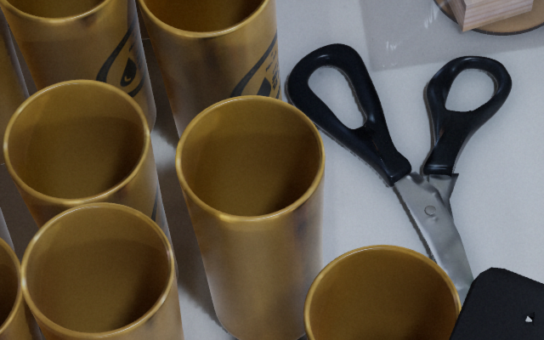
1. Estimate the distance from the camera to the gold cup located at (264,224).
0.804 m
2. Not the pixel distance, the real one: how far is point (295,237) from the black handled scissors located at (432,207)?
0.140 m
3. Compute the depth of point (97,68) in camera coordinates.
0.902 m
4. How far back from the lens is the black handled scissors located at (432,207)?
0.948 m
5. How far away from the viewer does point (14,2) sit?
0.910 m
